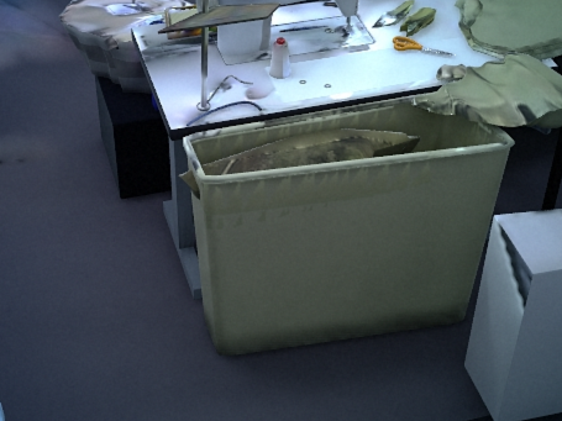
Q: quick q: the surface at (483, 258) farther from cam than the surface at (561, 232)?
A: yep
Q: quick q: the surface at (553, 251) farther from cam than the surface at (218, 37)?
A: nope
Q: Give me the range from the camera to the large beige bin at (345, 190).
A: The camera is 9.9 ft from the large beige bin at (345, 190).
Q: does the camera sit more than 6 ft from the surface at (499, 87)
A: yep
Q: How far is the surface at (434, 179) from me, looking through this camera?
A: 10.0 ft or so.
